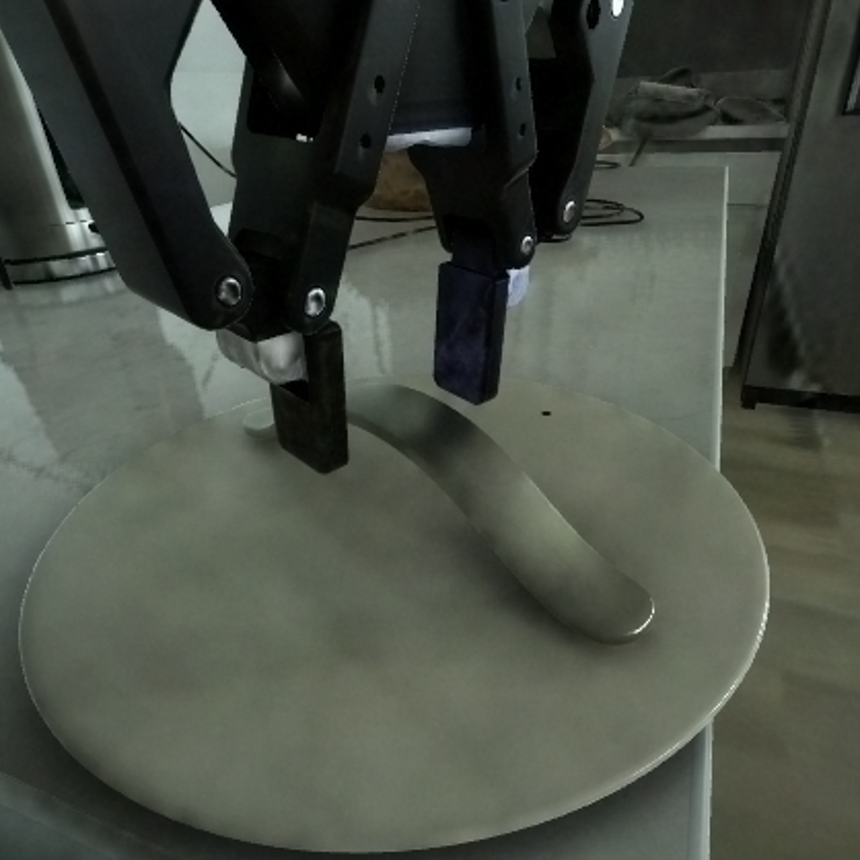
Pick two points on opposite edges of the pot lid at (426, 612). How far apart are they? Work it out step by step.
True size ≈ 17.8 cm
Opposite edges: (20, 612), (767, 612)
Size in pixels = 767 - 20 = 747 px
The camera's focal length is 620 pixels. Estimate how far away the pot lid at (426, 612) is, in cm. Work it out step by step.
Distance = focal length · true size / size in pixels = 620 · 17.8 / 747 = 14.8 cm
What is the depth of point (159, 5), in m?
0.085
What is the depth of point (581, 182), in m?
0.169
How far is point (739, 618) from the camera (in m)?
0.140
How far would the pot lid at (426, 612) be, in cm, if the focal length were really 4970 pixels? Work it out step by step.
Distance = focal length · true size / size in pixels = 4970 · 17.8 / 747 = 118.4 cm
